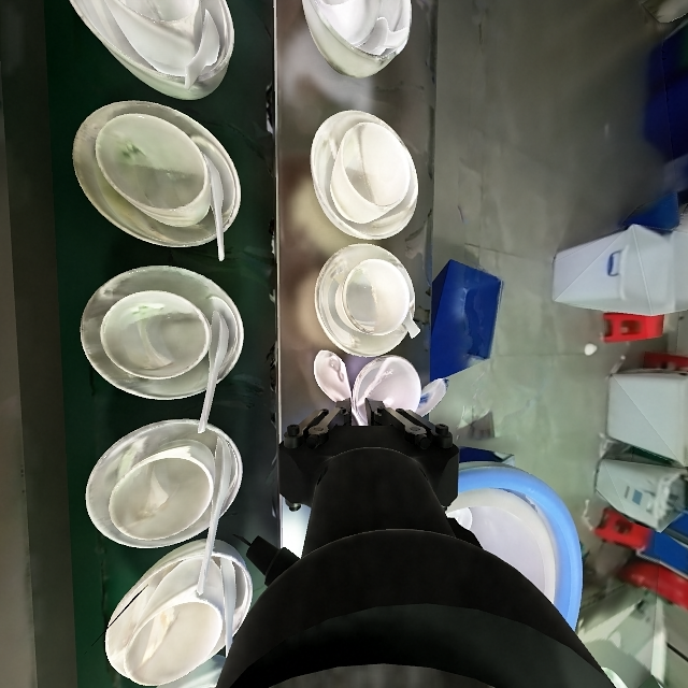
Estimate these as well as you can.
does the spot at pixel (x=491, y=319) sit closer to the lens than the spot at pixel (x=143, y=25) does
1: Yes
2: No

2

what is distance of the cup at (x=368, y=163) to the camera
1: 23 centimeters
2: 13 centimeters

1

How far does the camera sit from the spoon at (x=219, y=354)?
1: 85 centimeters
2: 21 centimeters
3: 53 centimeters
4: 33 centimeters

2

The cup at (x=368, y=163) from the spoon at (x=219, y=354), distance?
1: 44 centimeters
2: 24 centimeters

2

What's the z-distance of the spot at pixel (x=550, y=665) from the camera?

3 centimeters

How far back from the lens is the spot at pixel (x=108, y=14)?
1: 9 centimeters
2: 13 centimeters
3: 6 centimeters
4: 19 centimeters

4

quick q: the spot at pixel (x=187, y=158) under 47 centimeters from the cam?
1: Yes
2: No

1

